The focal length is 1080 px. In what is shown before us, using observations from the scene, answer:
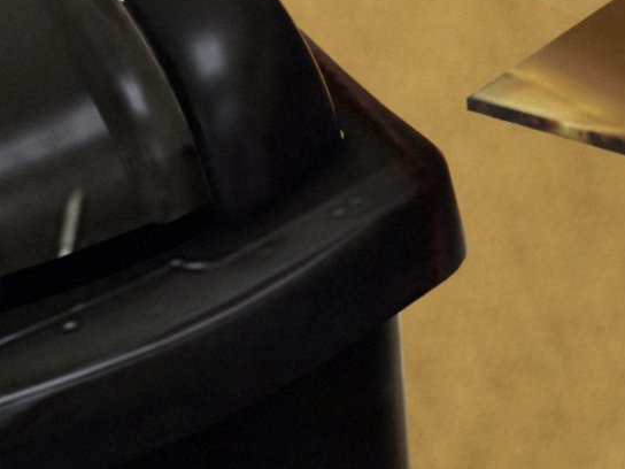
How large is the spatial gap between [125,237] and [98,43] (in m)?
0.37

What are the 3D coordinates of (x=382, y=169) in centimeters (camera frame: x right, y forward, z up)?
(2.2, 34.7, 2.1)

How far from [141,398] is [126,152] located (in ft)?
0.26

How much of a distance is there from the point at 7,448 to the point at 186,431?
52 mm

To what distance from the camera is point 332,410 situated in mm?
374

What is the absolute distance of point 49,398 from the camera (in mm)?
301

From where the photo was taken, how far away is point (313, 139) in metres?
0.35

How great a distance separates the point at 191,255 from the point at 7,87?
0.261ft

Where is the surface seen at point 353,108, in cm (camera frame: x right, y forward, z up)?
(1.4, 37.2, 4.3)

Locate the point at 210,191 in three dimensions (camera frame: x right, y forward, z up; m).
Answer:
(-0.033, 0.348, 0.014)

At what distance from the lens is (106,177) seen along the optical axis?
1.107 feet

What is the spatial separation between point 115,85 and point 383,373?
0.14 meters

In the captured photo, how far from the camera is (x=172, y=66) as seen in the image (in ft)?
1.12

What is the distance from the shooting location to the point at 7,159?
331mm

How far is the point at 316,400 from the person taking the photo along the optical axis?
367 mm

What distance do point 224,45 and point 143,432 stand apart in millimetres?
123

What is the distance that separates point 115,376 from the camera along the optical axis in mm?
306

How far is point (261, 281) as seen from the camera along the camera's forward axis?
323mm
